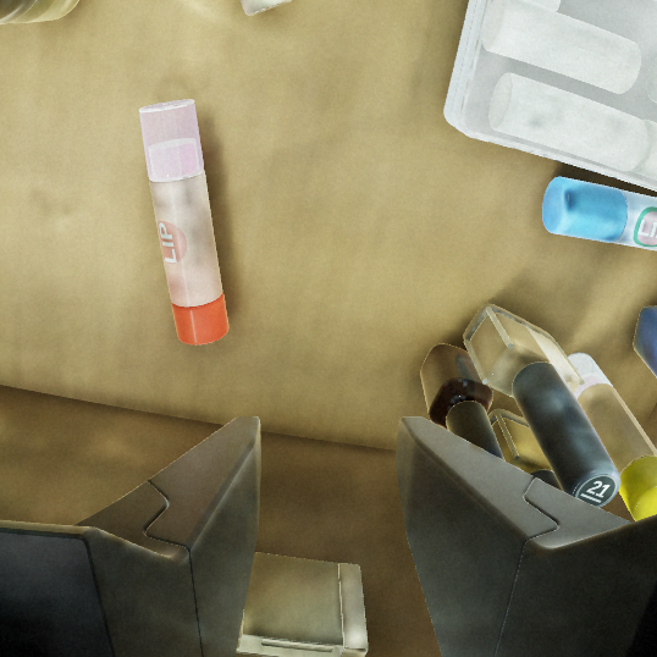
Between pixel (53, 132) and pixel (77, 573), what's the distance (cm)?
Approx. 17.0 centimeters.

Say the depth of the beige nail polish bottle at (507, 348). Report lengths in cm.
Approx. 17.9 centimeters.

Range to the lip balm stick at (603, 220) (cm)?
Approx. 17.3 centimeters.

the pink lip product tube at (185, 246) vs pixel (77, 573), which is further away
The pink lip product tube at (185, 246).

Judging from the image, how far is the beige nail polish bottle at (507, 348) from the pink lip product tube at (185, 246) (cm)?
Approx. 9.9 centimeters.

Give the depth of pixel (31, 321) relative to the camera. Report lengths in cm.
Approx. 20.0 centimeters.

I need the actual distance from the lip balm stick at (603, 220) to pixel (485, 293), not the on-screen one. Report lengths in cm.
Approx. 4.8 centimeters.

